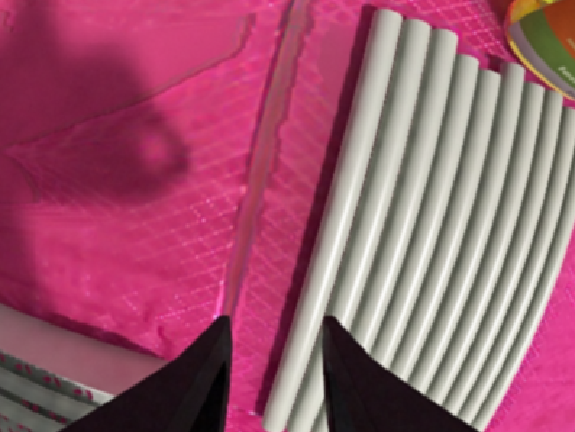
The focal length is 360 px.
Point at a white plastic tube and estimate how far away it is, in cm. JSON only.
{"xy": [381, 34], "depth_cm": 18.4}
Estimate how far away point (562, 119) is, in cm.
19.2
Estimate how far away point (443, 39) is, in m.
0.183
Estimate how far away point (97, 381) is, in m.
0.186
